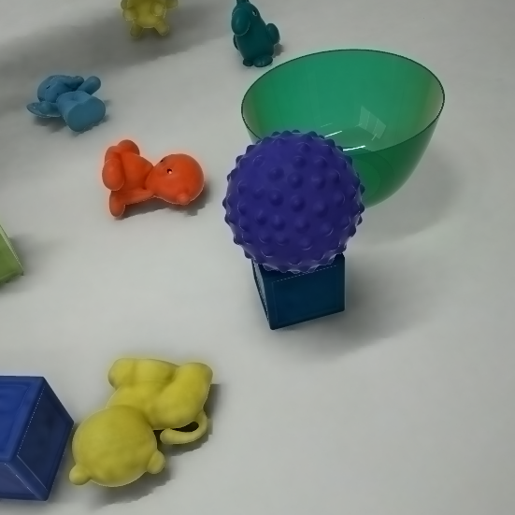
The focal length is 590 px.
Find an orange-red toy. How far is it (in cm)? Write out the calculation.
Location: (180, 174)
Edges: (103, 181), (198, 164)
Size in pixels = √((198 - 103)² + (181 - 164)²) = 97 px
True size ≈ 8.3 cm
Depth = focal length · true size / size in pixels = 590 · 8.3 / 97 = 50.5 cm
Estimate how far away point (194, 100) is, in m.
0.636
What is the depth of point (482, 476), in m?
0.321
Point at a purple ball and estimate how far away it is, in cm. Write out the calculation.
Location: (306, 209)
Edges: (286, 271), (301, 132)
Size in pixels = √((301 - 286)² + (271 - 132)²) = 140 px
True size ≈ 8.0 cm
Depth = focal length · true size / size in pixels = 590 · 8.0 / 140 = 33.7 cm
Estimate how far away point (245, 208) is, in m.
0.327
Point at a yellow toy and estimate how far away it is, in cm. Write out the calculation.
Location: (132, 447)
Edges: (84, 419), (206, 429)
Size in pixels = √((206 - 84)² + (429 - 419)²) = 122 px
True size ≈ 7.3 cm
Depth = focal length · true size / size in pixels = 590 · 7.3 / 122 = 35.3 cm
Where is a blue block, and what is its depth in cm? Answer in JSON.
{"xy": [14, 434], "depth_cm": 31.7}
